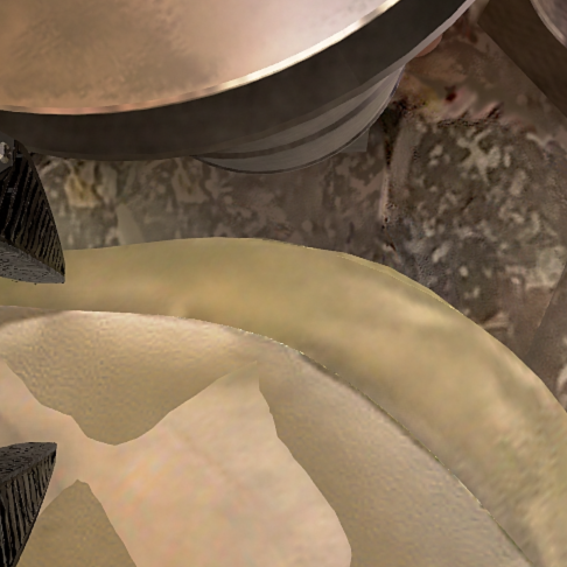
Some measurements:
Operator: Compute the depth of the spot at (x=176, y=460) in camera coordinates. Give it in metres. Just the number.
Robot: 0.208
Operator: Give the depth of the pale yellow disc at pixel (x=404, y=499) relative to the camera. Give it in metres. Just the number.
Robot: 0.191
Operator: Range to the spot at (x=429, y=527) in metres? Just the number.
Robot: 0.190
Operator: What's the range from the camera to the spot at (x=427, y=504) in metres? Just the number.
Robot: 0.189
